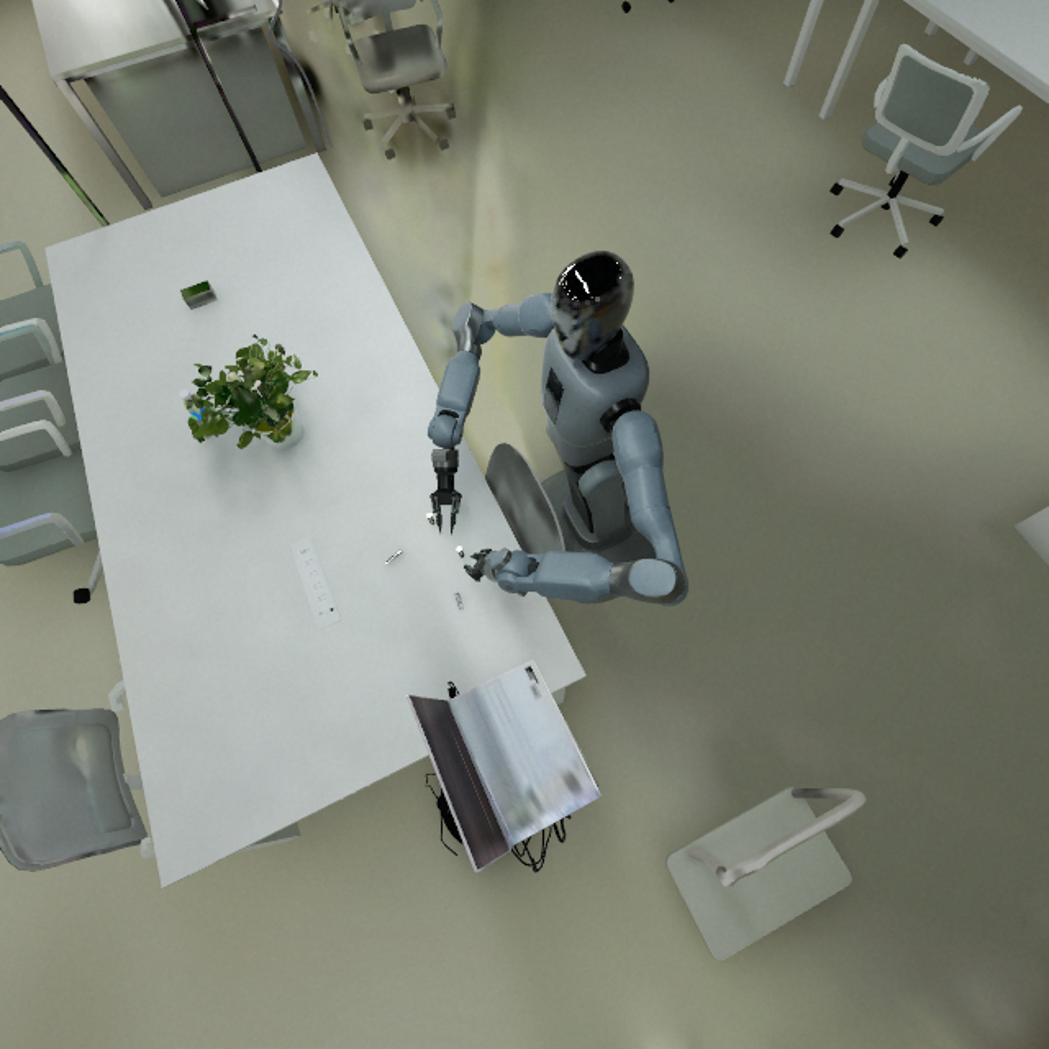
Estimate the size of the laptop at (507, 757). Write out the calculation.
Physical span: about 35.8 cm
Endpoints: (479, 685), (536, 832)
Span in pixels = sqrt((536 - 479)^2 + (832 - 685)^2) = 158 px
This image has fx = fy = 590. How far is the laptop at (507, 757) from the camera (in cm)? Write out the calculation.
Distance from the camera = focal length * physical span / span in pixels = 590 * 35.8 / 158 = 133.7 cm
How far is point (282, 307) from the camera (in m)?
2.223
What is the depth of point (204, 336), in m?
2.180
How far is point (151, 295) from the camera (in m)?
2.274
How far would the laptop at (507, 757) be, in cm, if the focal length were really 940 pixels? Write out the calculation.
Distance from the camera = focal length * physical span / span in pixels = 940 * 35.8 / 158 = 213.0 cm
